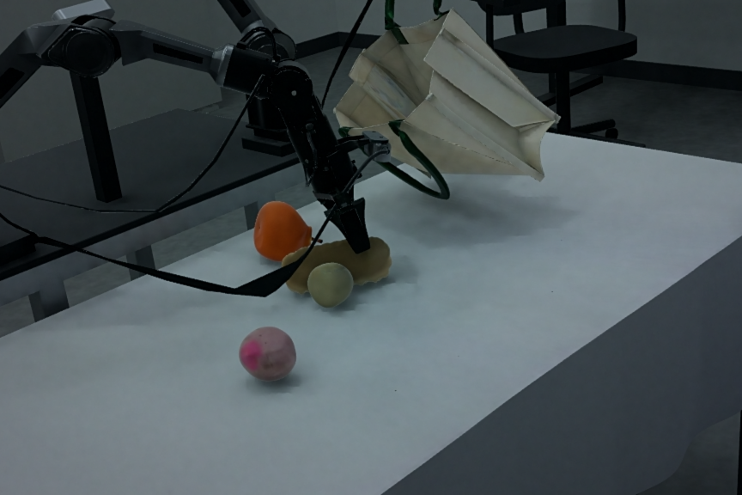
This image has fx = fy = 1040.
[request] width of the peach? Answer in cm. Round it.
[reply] approximately 6 cm
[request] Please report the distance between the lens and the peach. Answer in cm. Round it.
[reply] approximately 118 cm
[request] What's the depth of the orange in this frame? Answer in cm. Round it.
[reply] approximately 150 cm
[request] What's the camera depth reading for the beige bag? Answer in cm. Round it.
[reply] approximately 150 cm
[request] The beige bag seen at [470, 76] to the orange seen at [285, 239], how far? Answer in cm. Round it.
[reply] approximately 35 cm
